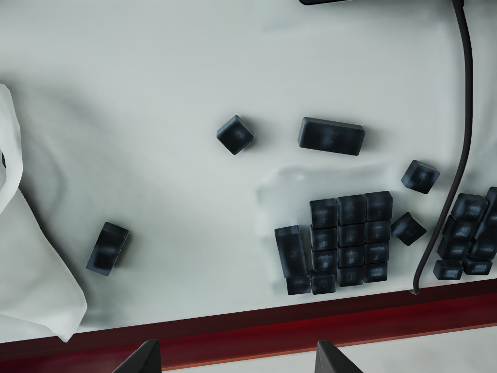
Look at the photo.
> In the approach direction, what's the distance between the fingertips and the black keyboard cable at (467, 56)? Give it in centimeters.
13.8
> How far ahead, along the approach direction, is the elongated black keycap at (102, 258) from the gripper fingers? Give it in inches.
6.2
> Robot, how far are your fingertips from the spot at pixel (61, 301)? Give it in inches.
8.3
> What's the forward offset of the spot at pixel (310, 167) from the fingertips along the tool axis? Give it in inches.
6.3
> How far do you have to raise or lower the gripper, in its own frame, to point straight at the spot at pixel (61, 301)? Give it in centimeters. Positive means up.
-9.0
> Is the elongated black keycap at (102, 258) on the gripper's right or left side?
left
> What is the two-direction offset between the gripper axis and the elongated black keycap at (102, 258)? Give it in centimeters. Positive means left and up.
(8.8, -6.1)
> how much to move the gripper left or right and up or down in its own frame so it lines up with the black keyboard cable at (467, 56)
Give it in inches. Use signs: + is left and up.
(-4.6, 2.5)
